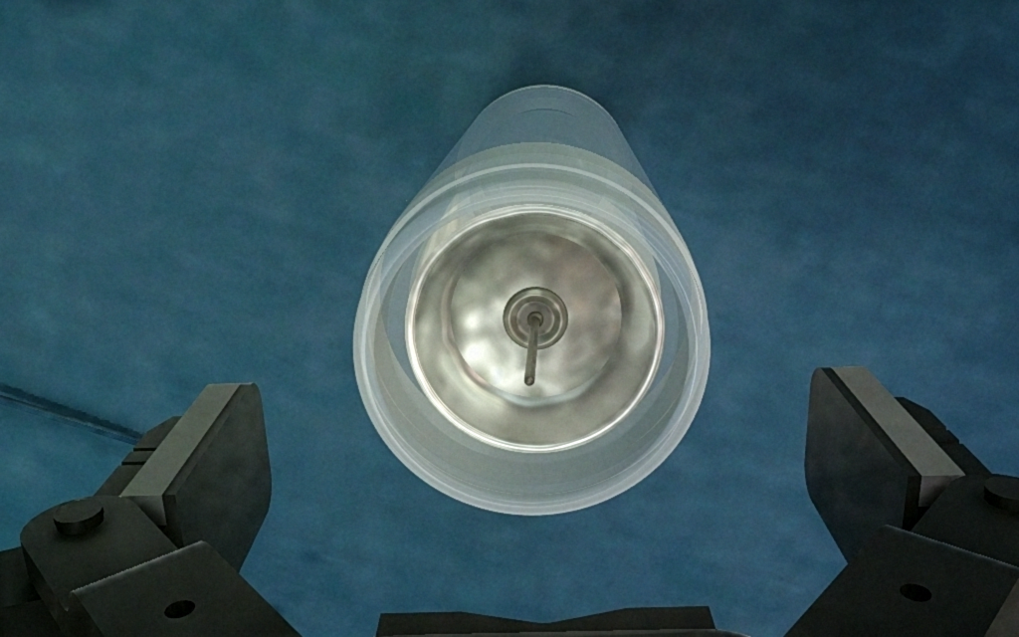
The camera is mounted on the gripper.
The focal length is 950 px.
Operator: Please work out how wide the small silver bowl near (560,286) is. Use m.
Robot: 0.047 m
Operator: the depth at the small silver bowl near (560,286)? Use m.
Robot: 0.179 m
